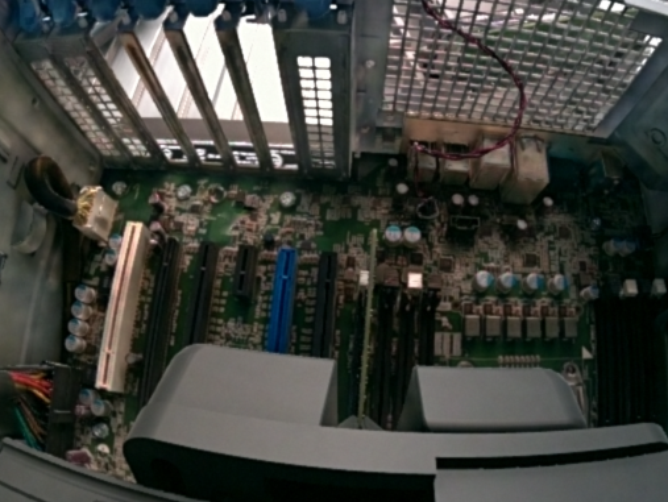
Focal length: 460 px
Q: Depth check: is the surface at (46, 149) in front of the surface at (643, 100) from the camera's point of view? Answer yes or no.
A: no
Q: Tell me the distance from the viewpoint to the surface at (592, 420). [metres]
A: 0.195
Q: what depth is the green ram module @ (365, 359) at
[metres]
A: 0.144
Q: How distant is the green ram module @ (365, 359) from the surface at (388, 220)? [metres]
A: 0.103
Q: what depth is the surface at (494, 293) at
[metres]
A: 0.218
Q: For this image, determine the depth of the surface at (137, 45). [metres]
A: 0.150
